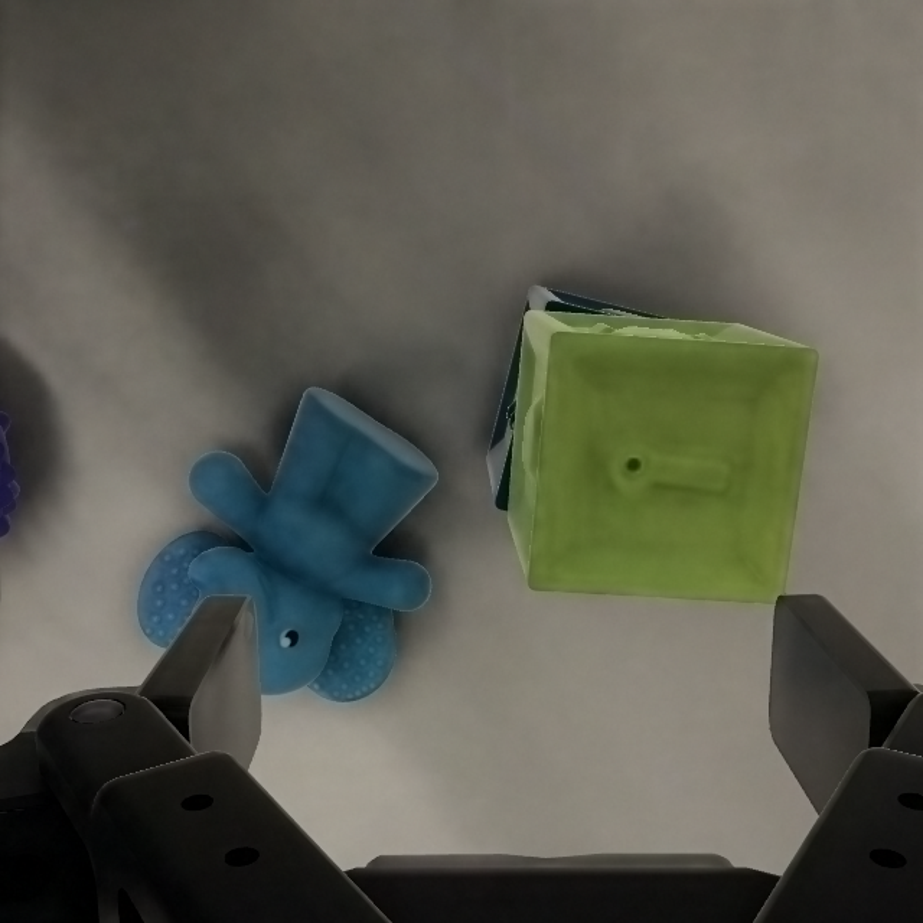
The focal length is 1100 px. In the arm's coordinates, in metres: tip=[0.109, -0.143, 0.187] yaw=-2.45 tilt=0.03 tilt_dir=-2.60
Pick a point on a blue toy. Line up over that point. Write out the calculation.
Blue toy: at (369, 467)
Spot straight below the gripper: (469, 423)
Gap right in the picture ≈ -0.028 m
Gap up in the picture ≈ -0.008 m
Picture right, in the arm's axes = (cos(yaw), sin(yaw)) = (cos(-2.45), sin(-2.45)) = (-0.770, -0.638)
Picture up, in the arm's axes = (-sin(yaw), cos(yaw)) = (0.638, -0.770)
Move = gap right · picture right + gap up · picture up = -0.028 · (-0.770, -0.638) + (-0.008) · (0.638, -0.770) = (0.016, 0.024) m
New position = tip + move = (0.109, -0.143) + (0.016, 0.024) = (0.125, -0.119) m
Distance to move = √(0.016² + 0.024²) = 0.029 m
Lined up already (within 0.02 m)? 0.029 ≥ 0.02, so no
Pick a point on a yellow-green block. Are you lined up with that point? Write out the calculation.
Yellow-green block: at (639, 475)
Spot straight below the gripper: (469, 423)
Gap right in the picture ≈ 0.030 m
Gap up in the picture ≈ 0.009 m, after correcting for the viewing angle (in raw pixels, the point is below the landing spot)
Picture right, in the arm's axes = (cos(yaw), sin(yaw)) = (cos(-2.45), sin(-2.45)) = (-0.770, -0.638)
Picture up, in the arm's axes = (-sin(yaw), cos(yaw)) = (0.638, -0.770)
Move = gap right · picture right + gap up · picture up = 0.030 · (-0.770, -0.638) + 0.009 · (0.638, -0.770) = (-0.017, -0.026) m
New position = tip + move = (0.109, -0.143) + (-0.017, -0.026) = (0.092, -0.169) m
Distance to move = √((-0.017)² + (-0.026)²) = 0.031 m
Lined up (within 0.02 m)? 0.031 ≥ 0.02, so no
